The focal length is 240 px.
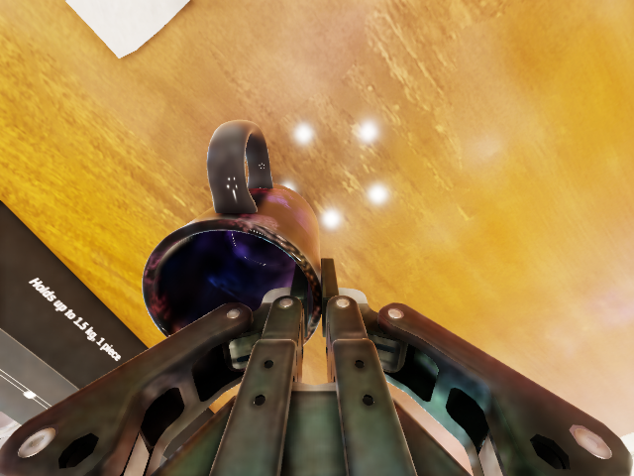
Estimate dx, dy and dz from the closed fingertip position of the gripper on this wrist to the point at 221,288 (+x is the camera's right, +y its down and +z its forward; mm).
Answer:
(-65, 15, 29)

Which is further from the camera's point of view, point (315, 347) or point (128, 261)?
point (315, 347)

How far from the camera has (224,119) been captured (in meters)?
0.182

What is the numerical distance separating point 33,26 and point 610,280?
1.705 ft

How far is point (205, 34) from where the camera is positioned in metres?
0.162

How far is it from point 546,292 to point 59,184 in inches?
18.14

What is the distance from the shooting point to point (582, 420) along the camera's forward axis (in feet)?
0.170

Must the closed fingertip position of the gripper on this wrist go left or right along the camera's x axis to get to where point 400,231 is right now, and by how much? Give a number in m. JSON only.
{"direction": "right", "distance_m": 0.077}

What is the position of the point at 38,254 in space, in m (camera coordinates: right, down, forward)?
(-0.251, 0.015, 0.215)

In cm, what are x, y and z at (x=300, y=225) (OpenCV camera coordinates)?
(-0.9, -0.7, 13.0)

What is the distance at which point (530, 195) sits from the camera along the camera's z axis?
20.3 centimetres

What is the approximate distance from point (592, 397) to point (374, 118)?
433mm

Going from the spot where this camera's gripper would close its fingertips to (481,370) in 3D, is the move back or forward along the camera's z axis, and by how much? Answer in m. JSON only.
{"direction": "back", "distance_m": 0.072}

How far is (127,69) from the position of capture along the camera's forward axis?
17.1 cm

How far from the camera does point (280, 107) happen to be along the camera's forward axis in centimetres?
17.9

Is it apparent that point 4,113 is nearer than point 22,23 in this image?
No

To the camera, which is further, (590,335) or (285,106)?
(590,335)

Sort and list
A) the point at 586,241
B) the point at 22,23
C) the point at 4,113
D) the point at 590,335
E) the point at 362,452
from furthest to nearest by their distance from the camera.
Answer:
the point at 590,335
the point at 586,241
the point at 4,113
the point at 22,23
the point at 362,452

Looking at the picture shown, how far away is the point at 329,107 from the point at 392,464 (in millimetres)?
194

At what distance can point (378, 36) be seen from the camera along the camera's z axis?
0.532ft

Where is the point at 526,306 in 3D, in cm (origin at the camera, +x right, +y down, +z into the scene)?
(21.7, 7.1, 24.6)

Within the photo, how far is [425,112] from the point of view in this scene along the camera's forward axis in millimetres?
179

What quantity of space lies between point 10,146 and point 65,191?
4.7 cm

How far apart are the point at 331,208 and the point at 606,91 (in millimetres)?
217

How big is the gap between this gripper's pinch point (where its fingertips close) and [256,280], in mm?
77

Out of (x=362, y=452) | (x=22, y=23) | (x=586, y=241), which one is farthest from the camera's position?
(x=586, y=241)

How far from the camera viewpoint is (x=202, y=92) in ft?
0.576
